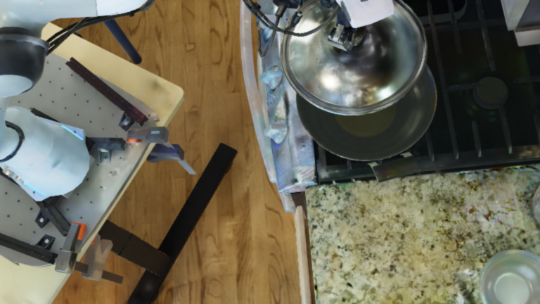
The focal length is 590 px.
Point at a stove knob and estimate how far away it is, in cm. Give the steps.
Location: (275, 73)
Endpoints: (265, 83), (280, 68)
Apparent size = sqrt((280 - 265)^2 + (83 - 68)^2) = 21 px
True size ≈ 4.8 cm
Depth = focal length * true size / apparent size = 590 * 4.8 / 21 = 134.9 cm
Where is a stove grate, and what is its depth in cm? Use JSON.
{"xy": [515, 154], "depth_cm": 113.3}
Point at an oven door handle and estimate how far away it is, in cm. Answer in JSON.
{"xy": [264, 145], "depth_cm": 130.7}
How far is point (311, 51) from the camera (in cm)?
107.0
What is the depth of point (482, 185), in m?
1.148
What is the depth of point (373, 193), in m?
1.172
